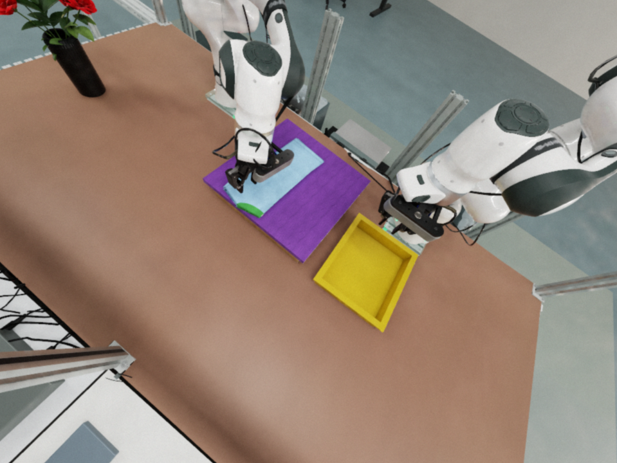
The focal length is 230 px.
Find the real distance, not the image one, between the black vase at (73, 49) and the low rectangular platform at (291, 230).
A: 102cm
B: 68cm
C: 152cm
=> A
How far back from the lens is the black vase at (73, 49)?
A: 82cm
B: 39cm
C: 19cm
D: 171cm
=> A
Estimate how far from the lens the low rectangular platform at (291, 230) is.
A: 80cm
B: 42cm
C: 12cm
D: 22cm
=> A
Compute the depth of the tub at (351, 278) in camera coordinates.
A: 89cm
B: 424cm
C: 41cm
D: 194cm
=> A
Is the spot at (117, 197) farther from the camera than the spot at (194, 381), or is it the other way around?
A: the spot at (194, 381)
B: the spot at (117, 197)
=> B
Report the depth value at the spot at (527, 332).
A: 27cm
B: 41cm
C: 97cm
D: 63cm
=> C
